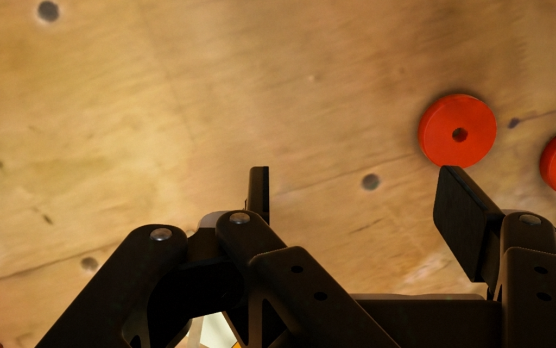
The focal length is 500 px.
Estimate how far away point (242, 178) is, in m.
0.257
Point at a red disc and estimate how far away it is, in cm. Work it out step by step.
Pixel: (479, 132)
Edge pixels: (417, 131), (496, 131)
Span in the image = 496 - 417 = 79 px
True span ≈ 3.8 cm
Depth = focal length * true span / span in the image = 500 * 3.8 / 79 = 24.1 cm
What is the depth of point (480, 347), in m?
0.086
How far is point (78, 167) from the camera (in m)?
0.251
